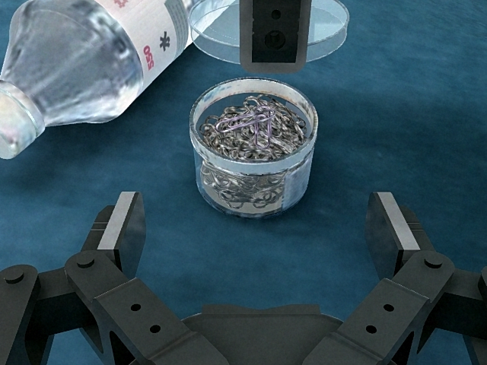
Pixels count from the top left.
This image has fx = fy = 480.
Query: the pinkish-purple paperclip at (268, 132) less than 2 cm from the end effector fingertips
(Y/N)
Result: N.
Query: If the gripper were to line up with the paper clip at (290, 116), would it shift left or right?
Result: right
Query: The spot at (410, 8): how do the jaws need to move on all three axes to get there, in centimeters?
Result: 11.7 to the right, then 3.6 up, then 20.6 forward
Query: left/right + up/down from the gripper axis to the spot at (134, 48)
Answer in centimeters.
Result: 5.9 to the left, then 4.0 up
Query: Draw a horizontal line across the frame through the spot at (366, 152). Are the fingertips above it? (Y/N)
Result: N.
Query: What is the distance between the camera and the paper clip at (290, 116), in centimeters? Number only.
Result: 22.5
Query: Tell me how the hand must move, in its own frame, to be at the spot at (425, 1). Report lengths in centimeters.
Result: 13.0 to the right, then 4.0 up, then 21.5 forward
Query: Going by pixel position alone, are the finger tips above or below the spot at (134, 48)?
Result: Below.
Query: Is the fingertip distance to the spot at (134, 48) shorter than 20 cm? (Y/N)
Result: Y.
